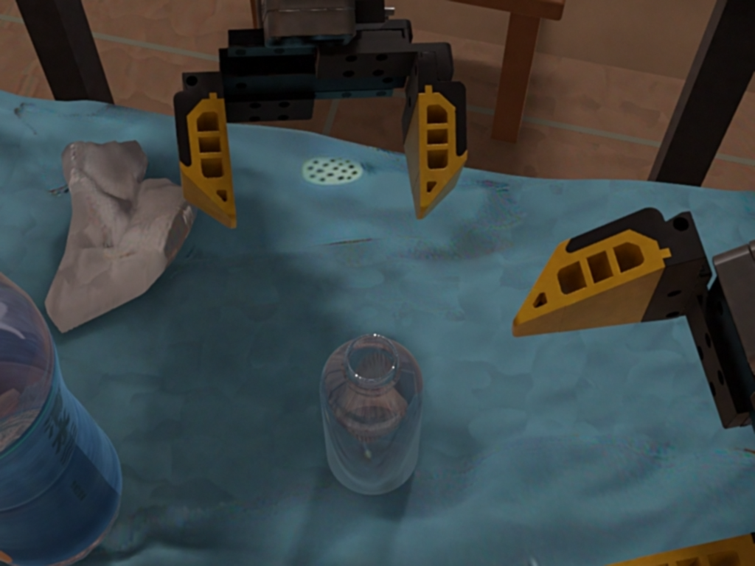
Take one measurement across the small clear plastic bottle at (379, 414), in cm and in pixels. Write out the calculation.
Real size ≈ 4.9 cm
Opposite edges: (322, 414), (421, 414)
Size in pixels = 421 - 322 = 99 px
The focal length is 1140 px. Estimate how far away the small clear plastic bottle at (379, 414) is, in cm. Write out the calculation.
Distance from the camera = focal length · real size / size in pixels = 1140 · 4.9 / 99 = 56.4 cm
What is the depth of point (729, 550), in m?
0.386
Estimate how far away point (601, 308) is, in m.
0.449
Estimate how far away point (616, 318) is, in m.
0.465
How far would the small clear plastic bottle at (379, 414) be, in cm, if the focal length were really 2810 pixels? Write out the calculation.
Distance from the camera = focal length · real size / size in pixels = 2810 · 4.9 / 99 = 139.1 cm
